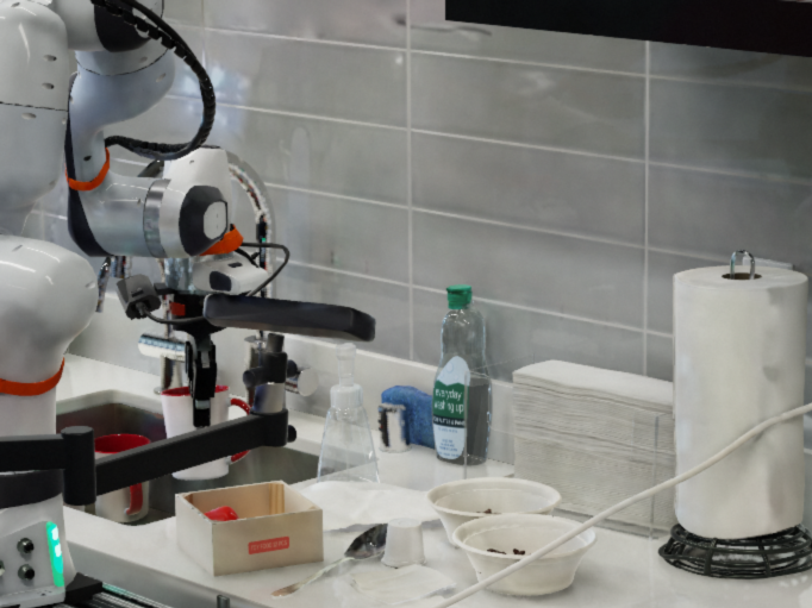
Looking at the picture, what's the actual width of the clear soap dispenser at pixel (x=341, y=442) (feet)? Digits only.
=> 0.2
What's the overall length of the clear soap dispenser at pixel (x=341, y=442) (feet)? Digits only.
=> 0.3
